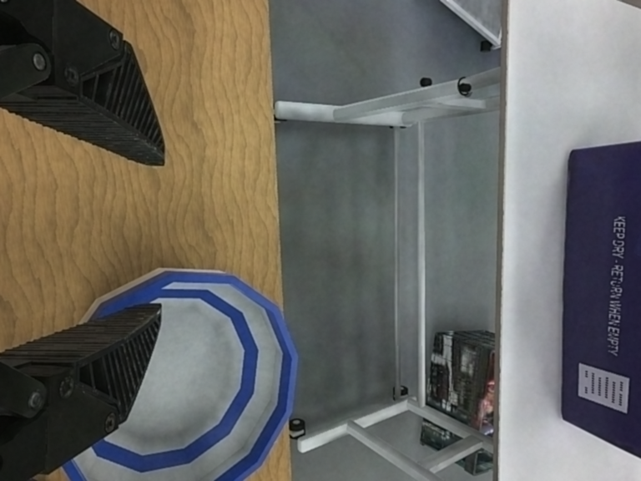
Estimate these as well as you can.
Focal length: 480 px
in-hand camera vertical offset from the gripper axis to the spot at (172, 330) (millimeters; use signs: + is down):
+51
TCP-closest the spot at (179, 54) or the spot at (104, 185):
spot at (104, 185)
end effector to the spot at (172, 330) axial (millimeters):
57
